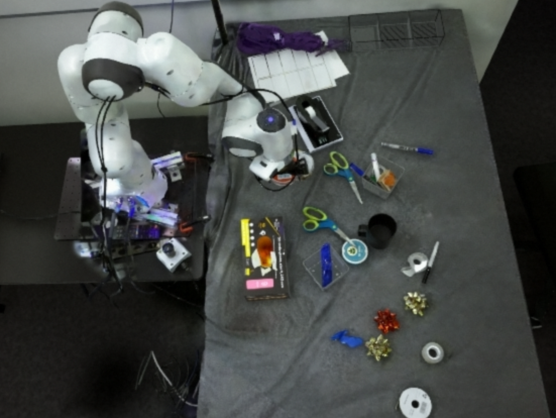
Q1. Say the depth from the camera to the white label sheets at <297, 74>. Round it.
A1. The white label sheets at <297, 74> lie at roughly 6 ft from the camera.

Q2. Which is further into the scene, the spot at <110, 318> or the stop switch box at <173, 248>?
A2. Comparing the stop switch box at <173, 248> and the spot at <110, 318>, the more distant object is the spot at <110, 318>.

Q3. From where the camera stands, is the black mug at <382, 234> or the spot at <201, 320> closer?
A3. Between the black mug at <382, 234> and the spot at <201, 320>, the one closer to the camera is the black mug at <382, 234>.

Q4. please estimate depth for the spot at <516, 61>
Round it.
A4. The depth of the spot at <516, 61> is 9 ft.

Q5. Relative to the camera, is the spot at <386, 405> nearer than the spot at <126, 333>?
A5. yes

